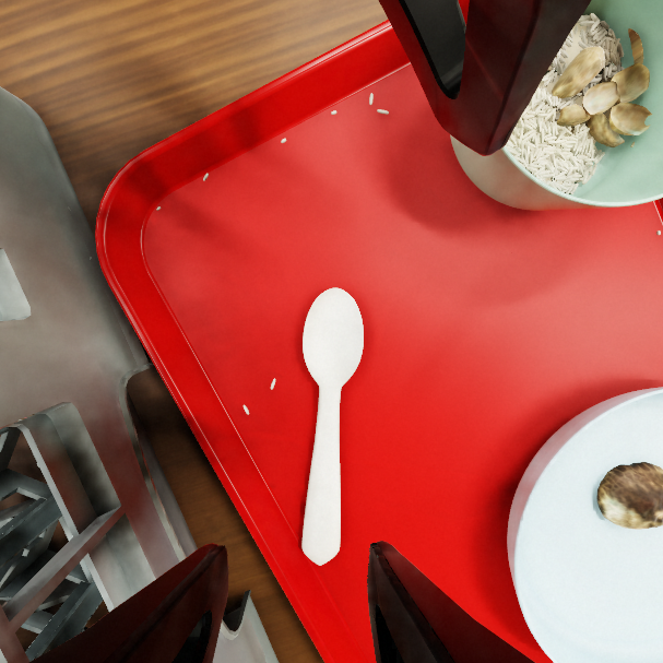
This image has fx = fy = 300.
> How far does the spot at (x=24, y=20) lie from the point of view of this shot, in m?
0.144 m
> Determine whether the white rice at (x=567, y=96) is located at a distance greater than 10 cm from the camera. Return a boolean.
true
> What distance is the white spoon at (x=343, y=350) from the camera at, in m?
0.168 m
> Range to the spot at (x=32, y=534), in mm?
136 mm
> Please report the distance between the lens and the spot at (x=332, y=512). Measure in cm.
17.5 cm
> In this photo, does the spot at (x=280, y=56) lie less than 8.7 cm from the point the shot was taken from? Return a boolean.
false
